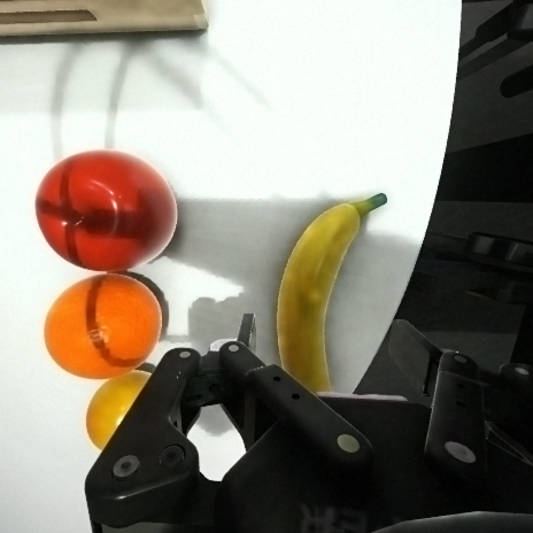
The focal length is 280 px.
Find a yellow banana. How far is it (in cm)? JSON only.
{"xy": [331, 247], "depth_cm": 17.9}
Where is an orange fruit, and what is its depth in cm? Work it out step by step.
Location: (84, 342)
Edges: (102, 273), (102, 379)
Apparent size = 379 - 273 = 106 px
True size ≈ 6.7 cm
Depth = focal length × true size / apparent size = 280 × 6.7 / 106 = 17.7 cm
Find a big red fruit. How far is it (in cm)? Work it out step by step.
Location: (126, 208)
Edges: (105, 149), (105, 271)
Apparent size = 271 - 149 = 122 px
True size ≈ 6.8 cm
Depth = focal length × true size / apparent size = 280 × 6.8 / 122 = 15.6 cm
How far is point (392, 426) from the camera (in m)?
0.079
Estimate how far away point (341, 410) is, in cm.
8.4
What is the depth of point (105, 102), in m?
0.192
